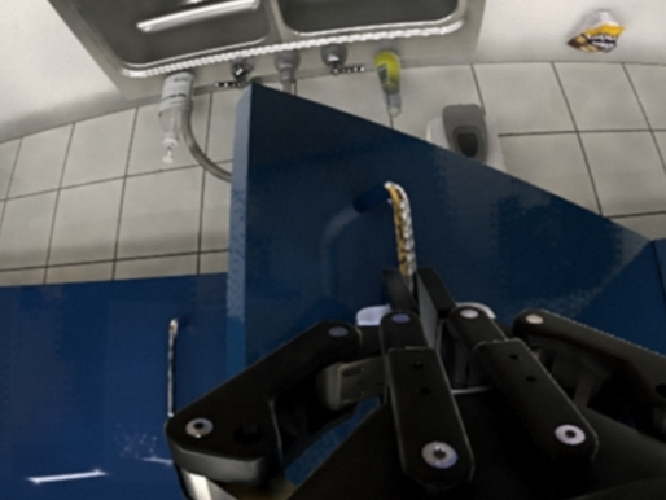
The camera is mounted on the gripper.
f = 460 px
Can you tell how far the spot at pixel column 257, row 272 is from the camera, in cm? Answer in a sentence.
The spot at pixel column 257, row 272 lies at roughly 16.4 cm from the camera.
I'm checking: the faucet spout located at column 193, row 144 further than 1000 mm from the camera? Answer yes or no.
No.
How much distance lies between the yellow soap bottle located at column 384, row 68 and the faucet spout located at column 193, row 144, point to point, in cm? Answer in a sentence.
The real-world distance between the yellow soap bottle located at column 384, row 68 and the faucet spout located at column 193, row 144 is approximately 43.1 cm.
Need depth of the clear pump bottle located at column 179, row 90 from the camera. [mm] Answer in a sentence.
Relative to the camera, the clear pump bottle located at column 179, row 90 sits at a depth of 916 mm.
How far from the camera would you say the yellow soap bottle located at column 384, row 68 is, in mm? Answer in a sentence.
The estimated depth of the yellow soap bottle located at column 384, row 68 from the camera is 904 mm.
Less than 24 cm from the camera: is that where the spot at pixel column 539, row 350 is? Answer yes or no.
Yes.
